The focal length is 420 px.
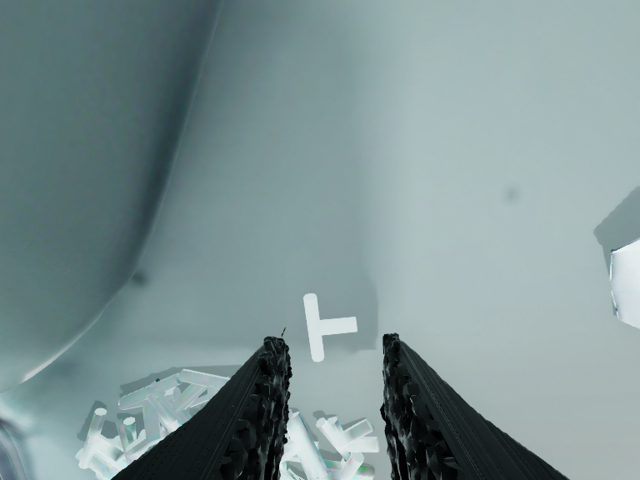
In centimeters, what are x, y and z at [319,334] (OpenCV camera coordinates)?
(0.0, 2.3, 10.2)

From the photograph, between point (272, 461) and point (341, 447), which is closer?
point (272, 461)

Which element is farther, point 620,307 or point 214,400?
point 620,307

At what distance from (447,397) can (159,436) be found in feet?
0.270

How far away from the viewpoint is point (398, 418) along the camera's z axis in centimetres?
7.6

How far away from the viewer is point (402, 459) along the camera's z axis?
0.077 metres

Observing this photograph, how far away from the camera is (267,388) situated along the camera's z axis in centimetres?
7.0

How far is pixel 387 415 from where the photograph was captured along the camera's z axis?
91 millimetres

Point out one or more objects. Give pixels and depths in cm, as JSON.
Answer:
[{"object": "white t-shape", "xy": [316, 335], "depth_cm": 10.2}]

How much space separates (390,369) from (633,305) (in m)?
0.063

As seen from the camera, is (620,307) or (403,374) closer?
(403,374)

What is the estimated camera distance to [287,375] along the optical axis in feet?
0.309

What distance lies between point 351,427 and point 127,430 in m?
0.063

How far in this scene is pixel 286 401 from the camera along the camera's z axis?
0.317ft

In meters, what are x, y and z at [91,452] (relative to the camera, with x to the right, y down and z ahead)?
(-0.065, 0.061, 0.119)

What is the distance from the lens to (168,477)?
0.046 m

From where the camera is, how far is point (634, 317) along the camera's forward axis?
0.328 ft
